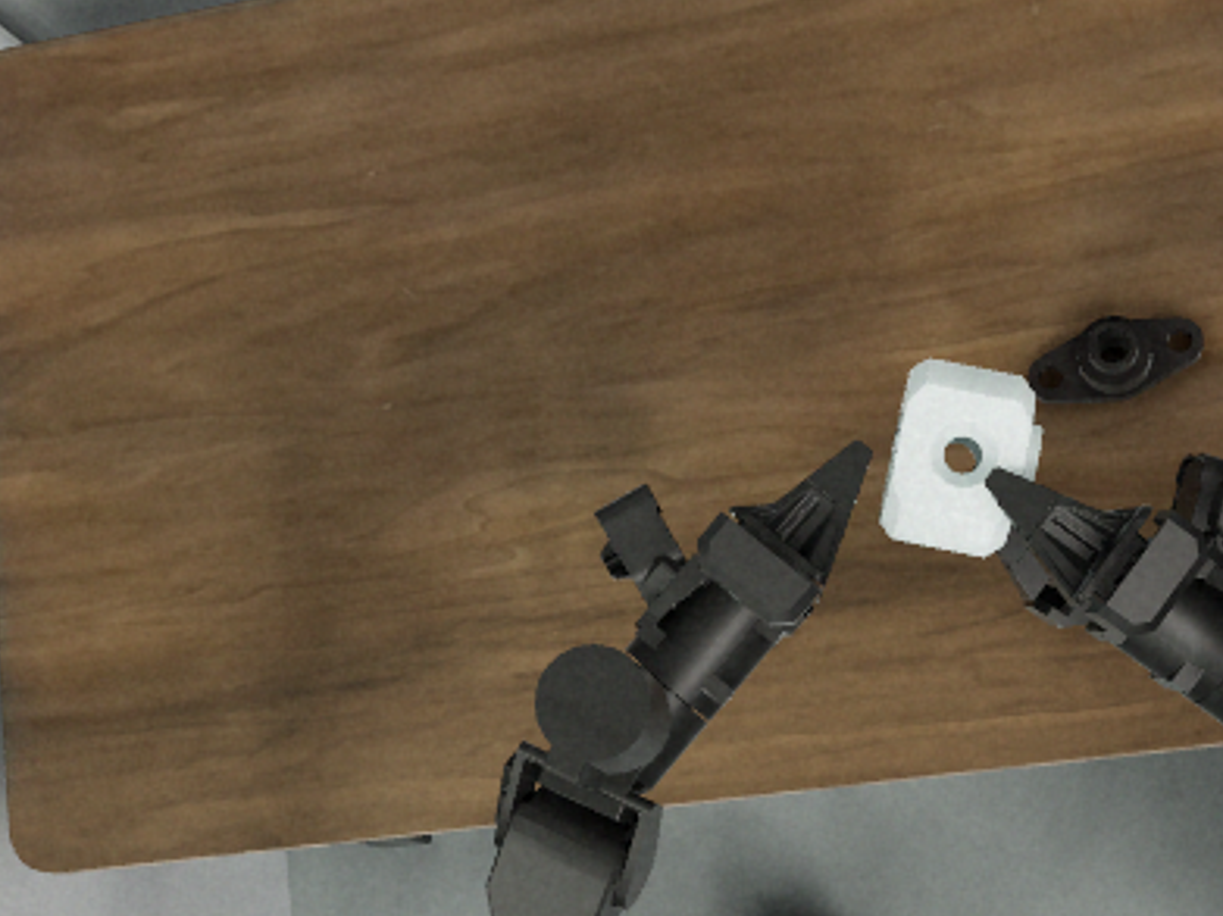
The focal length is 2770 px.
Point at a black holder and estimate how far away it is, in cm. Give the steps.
Position in the image: (1133, 370)
Edge pixels: (1036, 359), (1197, 359)
Size in the image = 1197 - 1036 = 161 px
True size ≈ 9.6 cm
Depth = focal length * true size / size in the image = 2770 * 9.6 / 161 = 165.2 cm
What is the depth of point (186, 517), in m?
1.891
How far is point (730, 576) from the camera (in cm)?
134.0
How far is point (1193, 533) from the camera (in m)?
1.322
